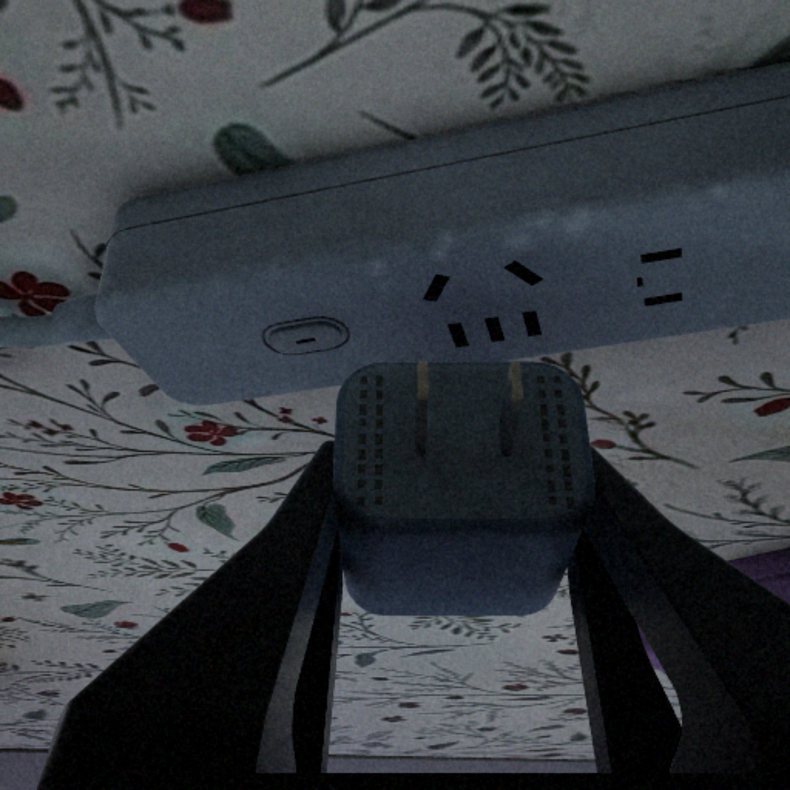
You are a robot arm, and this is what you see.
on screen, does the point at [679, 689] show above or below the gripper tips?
Below
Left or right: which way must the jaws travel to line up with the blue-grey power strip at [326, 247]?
Left
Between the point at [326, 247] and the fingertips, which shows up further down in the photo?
The fingertips
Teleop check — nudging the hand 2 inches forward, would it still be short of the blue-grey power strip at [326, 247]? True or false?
False
